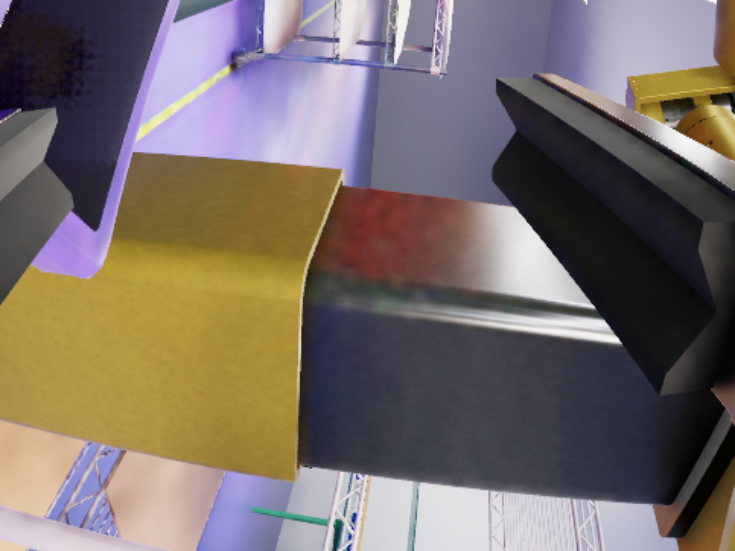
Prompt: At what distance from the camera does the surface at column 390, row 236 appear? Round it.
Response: 37 cm

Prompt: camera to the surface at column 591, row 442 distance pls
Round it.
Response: 35 cm

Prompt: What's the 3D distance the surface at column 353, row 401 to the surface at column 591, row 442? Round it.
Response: 14 cm

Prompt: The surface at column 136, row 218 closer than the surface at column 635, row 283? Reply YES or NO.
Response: NO

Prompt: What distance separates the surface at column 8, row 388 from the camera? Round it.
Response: 37 cm

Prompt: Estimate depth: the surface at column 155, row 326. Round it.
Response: 33 cm

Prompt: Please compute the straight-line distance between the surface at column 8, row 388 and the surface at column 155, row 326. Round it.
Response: 14 cm

